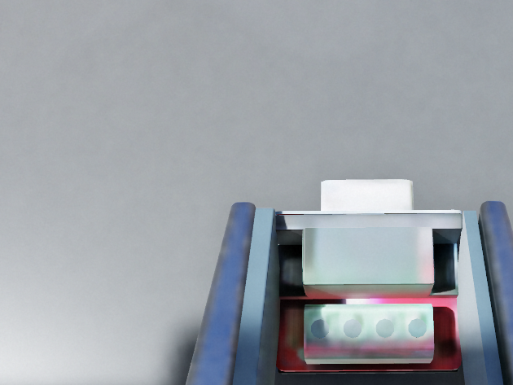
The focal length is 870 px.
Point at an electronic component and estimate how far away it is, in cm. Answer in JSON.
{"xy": [349, 308], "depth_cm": 13.9}
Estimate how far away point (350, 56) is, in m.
0.209
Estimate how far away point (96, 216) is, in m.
0.196
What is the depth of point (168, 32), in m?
0.211
